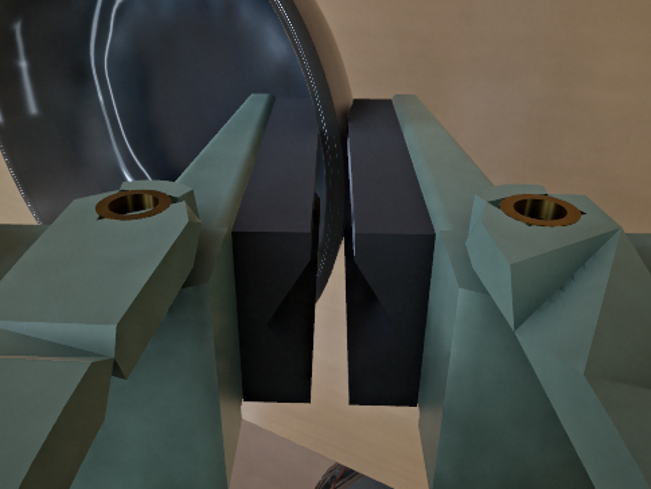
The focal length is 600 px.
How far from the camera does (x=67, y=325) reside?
0.033 metres

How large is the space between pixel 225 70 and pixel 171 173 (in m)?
0.032

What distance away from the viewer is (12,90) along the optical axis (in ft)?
0.429

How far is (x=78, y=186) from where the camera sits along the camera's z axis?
14.2 centimetres

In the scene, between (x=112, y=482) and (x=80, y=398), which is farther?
(x=112, y=482)

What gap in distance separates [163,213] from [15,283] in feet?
0.041

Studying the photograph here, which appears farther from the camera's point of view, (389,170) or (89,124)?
(89,124)

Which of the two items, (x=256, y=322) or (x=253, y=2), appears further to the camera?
(x=253, y=2)

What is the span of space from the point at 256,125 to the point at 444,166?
0.093ft

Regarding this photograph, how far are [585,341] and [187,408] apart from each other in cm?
3.3

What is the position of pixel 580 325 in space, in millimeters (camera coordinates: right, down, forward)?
(15, 5, 35)

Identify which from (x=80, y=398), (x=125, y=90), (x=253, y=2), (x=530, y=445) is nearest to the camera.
(x=80, y=398)

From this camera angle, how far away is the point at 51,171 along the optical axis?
0.458ft

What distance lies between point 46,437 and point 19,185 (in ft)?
0.416

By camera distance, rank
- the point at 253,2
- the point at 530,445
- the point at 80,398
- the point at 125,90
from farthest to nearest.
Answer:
the point at 125,90 → the point at 253,2 → the point at 530,445 → the point at 80,398

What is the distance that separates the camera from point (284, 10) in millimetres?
80

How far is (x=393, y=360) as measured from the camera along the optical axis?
0.063 m

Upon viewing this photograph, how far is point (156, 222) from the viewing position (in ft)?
0.147

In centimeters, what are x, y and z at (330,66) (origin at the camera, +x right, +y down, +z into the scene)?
(0.1, -2.6, 8.6)

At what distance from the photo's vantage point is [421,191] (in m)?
0.065

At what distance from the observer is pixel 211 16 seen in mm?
113

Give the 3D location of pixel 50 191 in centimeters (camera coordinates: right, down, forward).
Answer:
(-6.5, -1.2, 13.9)

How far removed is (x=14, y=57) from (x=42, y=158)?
0.023 meters
